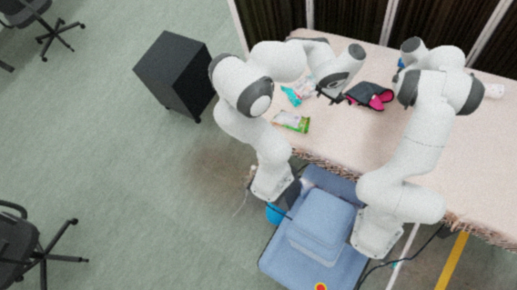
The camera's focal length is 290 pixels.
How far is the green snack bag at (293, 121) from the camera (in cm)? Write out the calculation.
Physical span ≈ 18.6 cm
Opposite edges: (274, 116), (308, 125)
Span in the image = √((308 − 274)² + (125 − 116)²) = 35 px
Depth = focal length × physical span ÷ span in the image = 290 × 18.6 ÷ 35 = 154.1 cm
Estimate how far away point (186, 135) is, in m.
2.517
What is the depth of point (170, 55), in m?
2.178
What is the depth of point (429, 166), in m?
0.806
